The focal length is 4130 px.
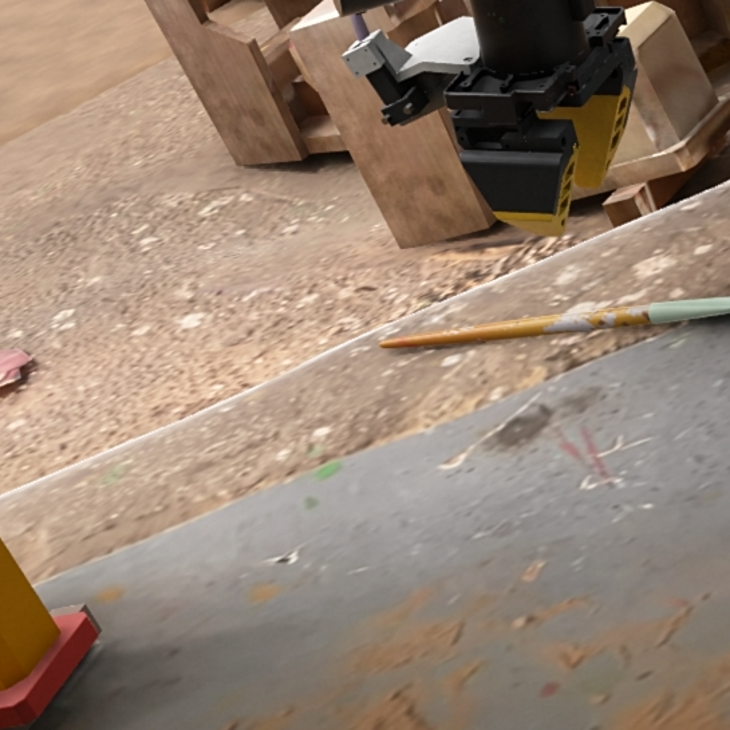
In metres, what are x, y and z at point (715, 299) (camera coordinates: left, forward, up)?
(-0.190, 2.238, 0.036)

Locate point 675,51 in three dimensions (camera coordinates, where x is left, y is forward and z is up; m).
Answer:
(-0.191, 2.538, 0.193)

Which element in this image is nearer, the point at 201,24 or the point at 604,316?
the point at 604,316

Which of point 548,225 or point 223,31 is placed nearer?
point 548,225

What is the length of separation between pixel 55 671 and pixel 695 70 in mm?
677

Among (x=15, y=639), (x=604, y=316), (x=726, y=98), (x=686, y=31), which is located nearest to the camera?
(x=15, y=639)

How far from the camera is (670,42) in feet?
8.32

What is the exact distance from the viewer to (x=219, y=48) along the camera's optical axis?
2.86m

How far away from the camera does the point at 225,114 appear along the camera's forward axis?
2899 millimetres

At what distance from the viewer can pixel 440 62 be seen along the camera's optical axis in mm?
2208

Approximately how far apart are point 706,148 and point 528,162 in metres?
0.37

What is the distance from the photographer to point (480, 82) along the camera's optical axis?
219.5cm

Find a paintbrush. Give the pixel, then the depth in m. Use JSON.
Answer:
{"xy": [689, 310], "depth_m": 2.241}

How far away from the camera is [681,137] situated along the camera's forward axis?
2527mm

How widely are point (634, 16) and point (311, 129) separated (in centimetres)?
39.7

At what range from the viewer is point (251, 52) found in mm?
2833

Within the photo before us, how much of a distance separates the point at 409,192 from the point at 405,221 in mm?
24

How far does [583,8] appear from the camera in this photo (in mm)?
2174
